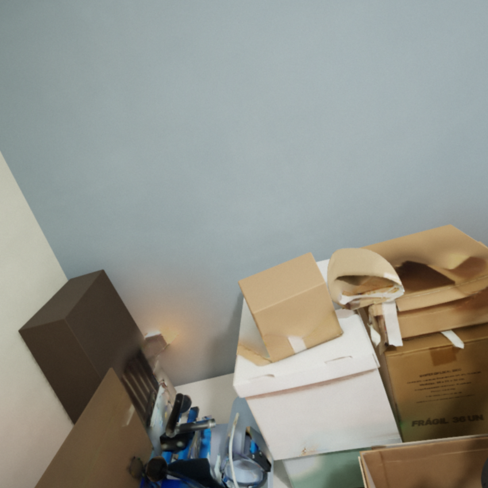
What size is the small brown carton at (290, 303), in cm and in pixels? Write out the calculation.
Actual size ≈ 18.7 cm
Endpoints: (274, 266), (309, 347)
Apparent size = √((309 - 274)² + (347 - 266)²) = 88 px
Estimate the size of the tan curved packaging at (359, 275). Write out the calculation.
Actual size ≈ 13.0 cm
Endpoints: (327, 284), (393, 267)
Apparent size = √((393 - 327)² + (284 - 267)²) = 68 px
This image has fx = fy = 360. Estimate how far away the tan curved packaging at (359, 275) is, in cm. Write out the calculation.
Depth = focal length · actual size / apparent size = 360 · 13.0 / 68 = 68.8 cm
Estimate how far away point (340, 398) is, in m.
0.707
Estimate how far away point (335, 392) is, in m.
0.703
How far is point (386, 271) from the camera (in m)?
0.702
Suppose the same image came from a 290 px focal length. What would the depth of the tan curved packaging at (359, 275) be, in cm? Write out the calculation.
Depth = focal length · actual size / apparent size = 290 · 13.0 / 68 = 55.4 cm
